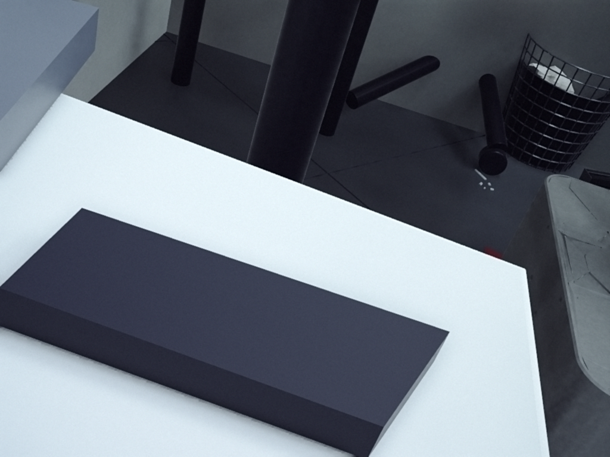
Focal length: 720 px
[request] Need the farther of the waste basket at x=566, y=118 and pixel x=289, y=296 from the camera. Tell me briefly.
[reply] The waste basket at x=566, y=118 is the farther one.
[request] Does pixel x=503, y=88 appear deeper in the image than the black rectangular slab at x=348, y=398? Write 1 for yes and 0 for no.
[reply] 1
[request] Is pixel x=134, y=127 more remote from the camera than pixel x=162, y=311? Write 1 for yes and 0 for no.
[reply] 1
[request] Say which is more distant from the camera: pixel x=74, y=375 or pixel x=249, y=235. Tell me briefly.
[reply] My answer is pixel x=249, y=235.
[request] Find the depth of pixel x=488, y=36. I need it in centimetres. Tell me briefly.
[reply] Approximately 169.1 cm.
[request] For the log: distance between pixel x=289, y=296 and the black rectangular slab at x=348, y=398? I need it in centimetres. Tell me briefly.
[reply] Roughly 3.1 cm in a straight line.
